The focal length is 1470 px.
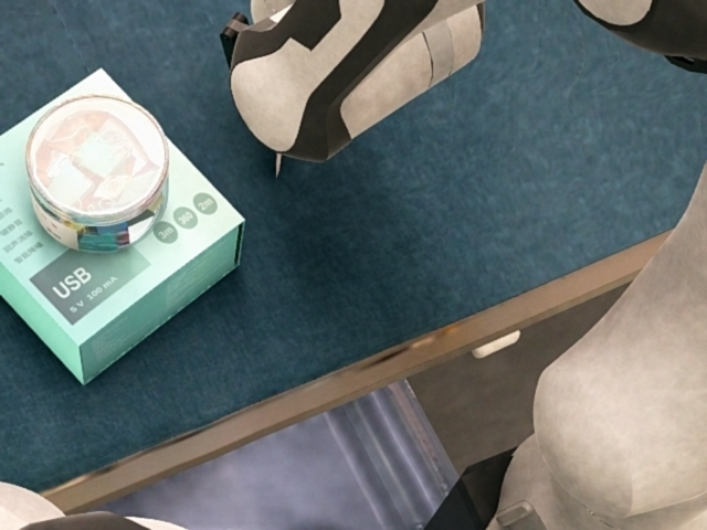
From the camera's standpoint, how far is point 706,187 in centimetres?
71.6

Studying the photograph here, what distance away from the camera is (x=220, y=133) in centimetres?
127.0

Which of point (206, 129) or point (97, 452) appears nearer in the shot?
point (97, 452)

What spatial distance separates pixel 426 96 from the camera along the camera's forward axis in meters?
1.31

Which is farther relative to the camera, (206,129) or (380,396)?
(380,396)

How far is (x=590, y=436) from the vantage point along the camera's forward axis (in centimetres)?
78.9

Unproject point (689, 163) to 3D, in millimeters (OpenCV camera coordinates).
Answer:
(301, -90, 1314)

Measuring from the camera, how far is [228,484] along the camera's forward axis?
1511 millimetres

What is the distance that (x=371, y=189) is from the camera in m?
1.27

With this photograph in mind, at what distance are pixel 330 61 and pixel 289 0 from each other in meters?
0.18

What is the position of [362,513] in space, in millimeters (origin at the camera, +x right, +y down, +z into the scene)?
(10, 257, 1515)

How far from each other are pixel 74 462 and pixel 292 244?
0.838 feet

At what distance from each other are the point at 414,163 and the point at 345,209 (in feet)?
0.25

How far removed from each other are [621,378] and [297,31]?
28.3 centimetres

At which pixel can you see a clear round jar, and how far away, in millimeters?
(114, 242), 1093 millimeters

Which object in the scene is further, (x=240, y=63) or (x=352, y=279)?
(x=352, y=279)

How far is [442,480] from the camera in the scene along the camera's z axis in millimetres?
1522

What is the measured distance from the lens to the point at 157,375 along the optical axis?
1.18 metres
